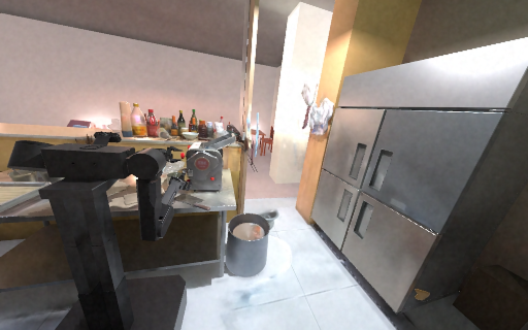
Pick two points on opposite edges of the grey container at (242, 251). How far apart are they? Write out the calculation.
Actual size: about 38.3 cm
Edge pixels: (227, 243), (268, 247)
Size in the image = sqrt((268 - 227)^2 + (247 - 243)^2) = 41 px
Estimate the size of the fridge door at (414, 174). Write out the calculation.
Actual size: about 70.6 cm
Edge pixels: (395, 209), (449, 111)
Size in the image = sqrt((449 - 395)^2 + (209 - 111)^2) = 112 px
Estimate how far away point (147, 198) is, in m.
0.763
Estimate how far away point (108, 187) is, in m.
0.689
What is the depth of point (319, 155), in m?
2.151
